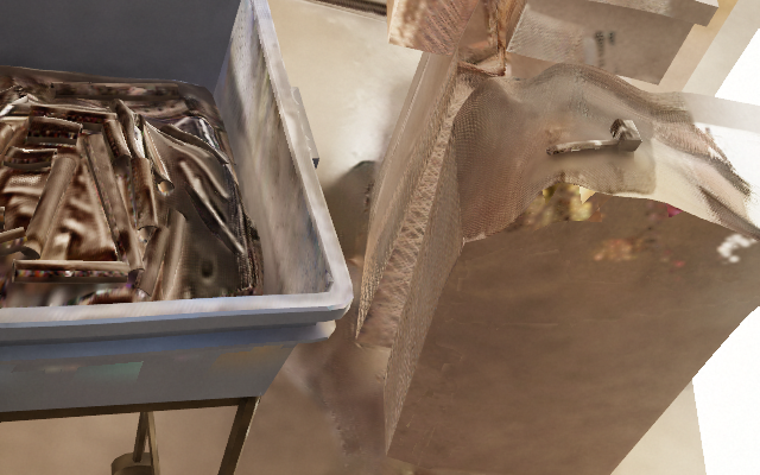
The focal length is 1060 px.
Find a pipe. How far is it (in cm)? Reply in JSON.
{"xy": [111, 274], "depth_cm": 71.3}
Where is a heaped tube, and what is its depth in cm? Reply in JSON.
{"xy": [103, 168], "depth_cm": 74.7}
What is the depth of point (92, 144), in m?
0.753
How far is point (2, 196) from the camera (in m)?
0.721
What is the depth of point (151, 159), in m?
0.783
